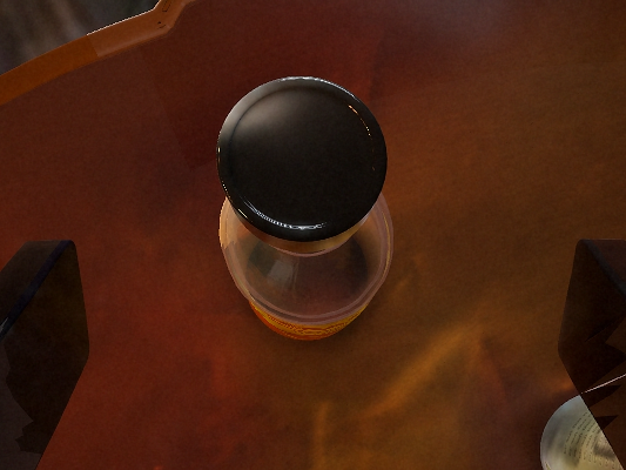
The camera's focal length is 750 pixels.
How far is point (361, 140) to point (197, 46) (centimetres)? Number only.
24
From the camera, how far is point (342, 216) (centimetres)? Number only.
15
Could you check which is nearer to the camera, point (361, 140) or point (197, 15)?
point (361, 140)
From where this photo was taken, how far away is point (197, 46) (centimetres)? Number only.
37
